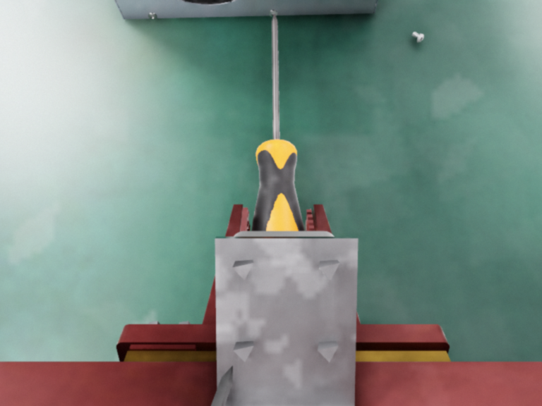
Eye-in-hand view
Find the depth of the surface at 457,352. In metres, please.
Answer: roughly 0.207 metres
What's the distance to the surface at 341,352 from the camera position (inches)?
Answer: roughly 3.4 inches
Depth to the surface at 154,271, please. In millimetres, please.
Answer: roughly 222 millimetres
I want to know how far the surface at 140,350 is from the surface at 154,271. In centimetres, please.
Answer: roughly 11.7 centimetres
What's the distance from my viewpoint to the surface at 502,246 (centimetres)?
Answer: roughly 22.2 centimetres
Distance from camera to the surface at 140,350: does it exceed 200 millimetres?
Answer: no
